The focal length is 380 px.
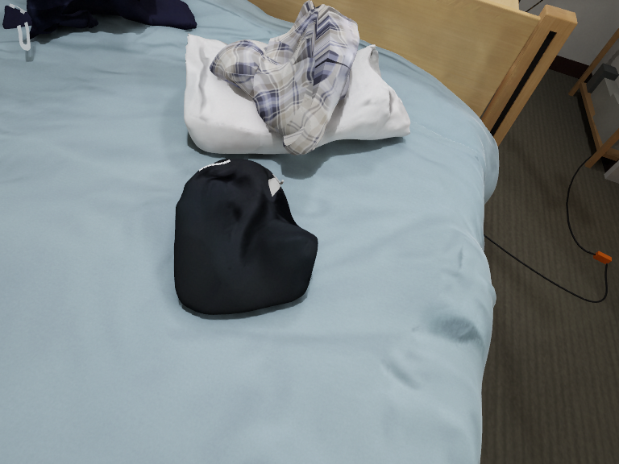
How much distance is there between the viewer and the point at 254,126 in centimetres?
56.8

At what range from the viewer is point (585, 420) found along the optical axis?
4.248ft

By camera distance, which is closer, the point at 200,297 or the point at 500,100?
the point at 200,297

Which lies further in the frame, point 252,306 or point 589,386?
point 589,386

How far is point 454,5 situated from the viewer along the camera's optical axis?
2.588 feet

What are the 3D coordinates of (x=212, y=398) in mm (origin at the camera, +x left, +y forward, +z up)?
(97, 383, -167)

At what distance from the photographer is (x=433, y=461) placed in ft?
1.259

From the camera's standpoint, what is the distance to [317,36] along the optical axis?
1.862 feet

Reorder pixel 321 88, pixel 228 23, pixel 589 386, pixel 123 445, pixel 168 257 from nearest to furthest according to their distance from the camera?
pixel 123 445 → pixel 168 257 → pixel 321 88 → pixel 228 23 → pixel 589 386

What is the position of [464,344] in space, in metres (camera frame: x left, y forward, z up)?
(-0.193, 0.475, -0.140)

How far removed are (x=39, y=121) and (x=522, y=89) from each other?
36.70 inches

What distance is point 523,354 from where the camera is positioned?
55.54 inches

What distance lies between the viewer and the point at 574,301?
161.1 centimetres

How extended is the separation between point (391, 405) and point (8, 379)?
38.1 centimetres

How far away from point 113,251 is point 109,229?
0.035 m

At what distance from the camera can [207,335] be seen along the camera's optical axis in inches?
16.71

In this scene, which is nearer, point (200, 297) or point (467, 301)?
point (200, 297)

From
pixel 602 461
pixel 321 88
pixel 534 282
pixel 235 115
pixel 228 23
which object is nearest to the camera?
pixel 321 88

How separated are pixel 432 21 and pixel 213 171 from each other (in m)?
0.640

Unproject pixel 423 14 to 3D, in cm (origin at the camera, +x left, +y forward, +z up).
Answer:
(-24.5, 82.0, 46.8)

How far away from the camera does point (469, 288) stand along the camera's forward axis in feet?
1.673

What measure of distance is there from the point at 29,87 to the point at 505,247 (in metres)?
1.781

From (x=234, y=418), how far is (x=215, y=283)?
0.138 m
